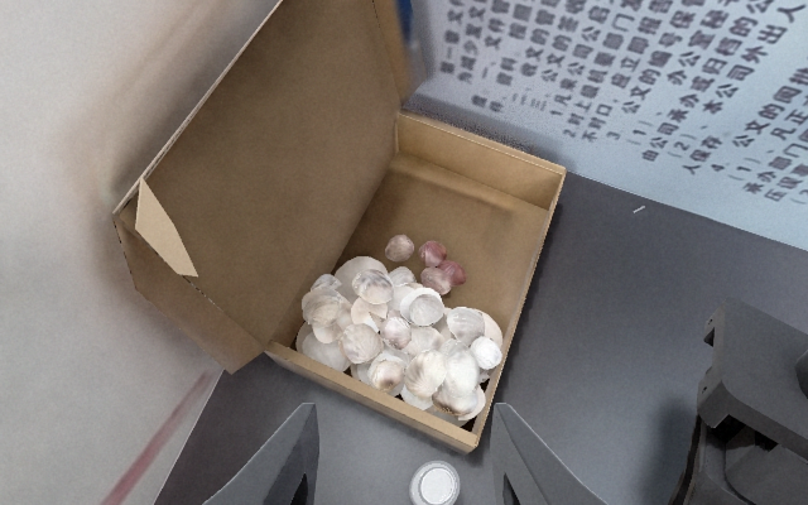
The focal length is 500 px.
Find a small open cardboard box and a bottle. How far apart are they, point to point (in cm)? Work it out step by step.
Small open cardboard box: at (297, 190), depth: about 24.9 cm
Bottle: at (433, 479), depth: about 23.3 cm
Difference across the image: about 15.2 cm
Depth difference = 24.9 - 23.3 = 1.6 cm
Distance = sqrt(difference across the image^2 + depth difference^2) = sqrt(15.2^2 + 1.6^2) = 15.3 cm
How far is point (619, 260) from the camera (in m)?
0.334
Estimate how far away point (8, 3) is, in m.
0.120
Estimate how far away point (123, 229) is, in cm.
16.5
